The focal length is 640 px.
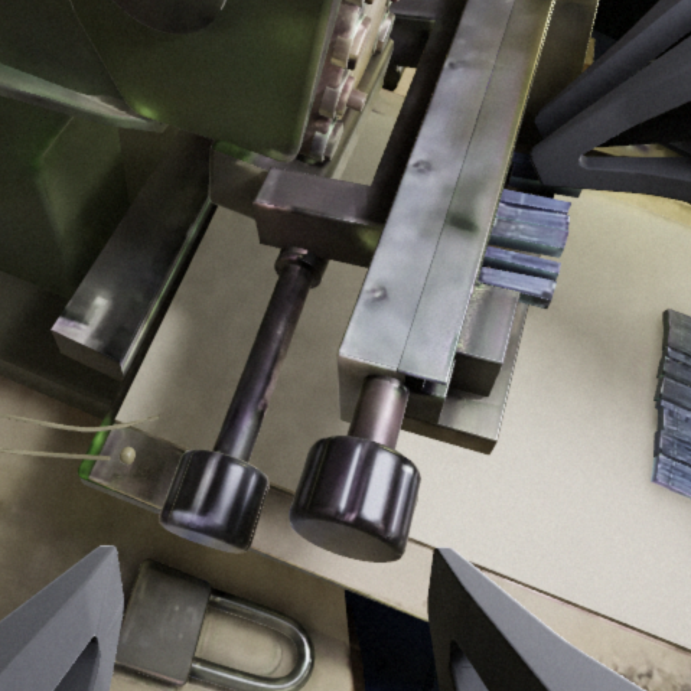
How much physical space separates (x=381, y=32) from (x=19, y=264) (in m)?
0.269

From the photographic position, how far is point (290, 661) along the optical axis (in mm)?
382

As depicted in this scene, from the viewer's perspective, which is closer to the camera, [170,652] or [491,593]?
[491,593]

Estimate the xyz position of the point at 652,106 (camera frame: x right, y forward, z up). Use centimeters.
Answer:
(8.6, 19.7, 6.7)

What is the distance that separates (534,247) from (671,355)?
0.195 metres

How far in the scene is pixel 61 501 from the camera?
393 millimetres

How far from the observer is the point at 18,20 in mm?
226

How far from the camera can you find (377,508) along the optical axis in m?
0.153

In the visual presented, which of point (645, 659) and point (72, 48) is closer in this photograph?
point (72, 48)

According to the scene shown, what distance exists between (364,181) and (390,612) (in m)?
0.297

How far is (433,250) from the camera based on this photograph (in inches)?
7.83

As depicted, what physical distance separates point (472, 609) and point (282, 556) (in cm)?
22.2

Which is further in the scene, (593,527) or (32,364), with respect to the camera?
(32,364)

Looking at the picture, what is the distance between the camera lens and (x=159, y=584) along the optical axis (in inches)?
14.39

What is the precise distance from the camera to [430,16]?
0.920ft

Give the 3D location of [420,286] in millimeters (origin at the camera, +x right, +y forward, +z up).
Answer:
(21, 192, 17)

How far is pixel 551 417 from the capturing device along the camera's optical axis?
0.354 m

